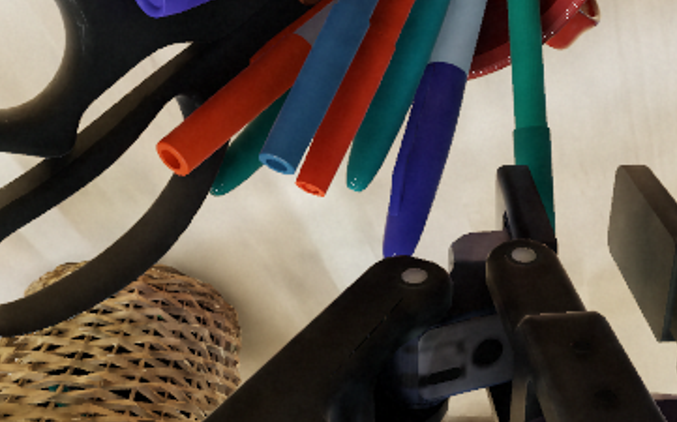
**depth of the black handled scissors at x=94, y=34**
It's about 13.8 centimeters away.

**Between the black handled scissors at x=94, y=34 and the point at x=460, y=387, what's the distance?**
Best guess: 9.0 centimeters.

**Okay, the point at x=75, y=45 versus the point at x=430, y=27: which one's closer to the camera?**
I'd say the point at x=75, y=45.

**what depth is the point at x=32, y=299 at**
Somewhere near 14.6 centimeters.

**Estimate the distance that separates the point at x=75, y=45 and the point at x=32, y=299.**
Close to 4.8 centimeters.

**How much farther off is the point at x=284, y=325 than the point at x=460, y=387?**
31.3 centimeters, approximately.

